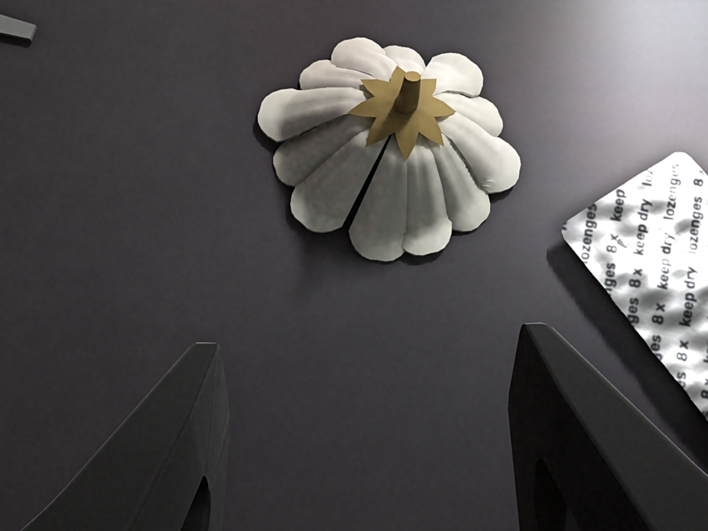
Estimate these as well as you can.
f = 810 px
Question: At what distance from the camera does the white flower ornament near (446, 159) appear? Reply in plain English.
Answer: Close to 0.184 m.

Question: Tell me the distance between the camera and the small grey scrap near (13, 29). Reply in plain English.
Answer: Approximately 0.216 m.

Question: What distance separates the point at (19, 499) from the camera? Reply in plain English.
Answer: Around 0.176 m.

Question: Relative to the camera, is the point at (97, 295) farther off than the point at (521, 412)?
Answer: Yes.

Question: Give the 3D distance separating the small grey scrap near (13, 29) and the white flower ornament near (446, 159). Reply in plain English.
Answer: About 0.122 m, straight-line.

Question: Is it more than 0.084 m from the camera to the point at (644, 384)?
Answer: Yes.

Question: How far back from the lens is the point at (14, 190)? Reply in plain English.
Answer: Somewhere near 0.202 m.

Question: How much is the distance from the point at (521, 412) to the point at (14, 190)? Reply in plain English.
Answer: Roughly 0.155 m.

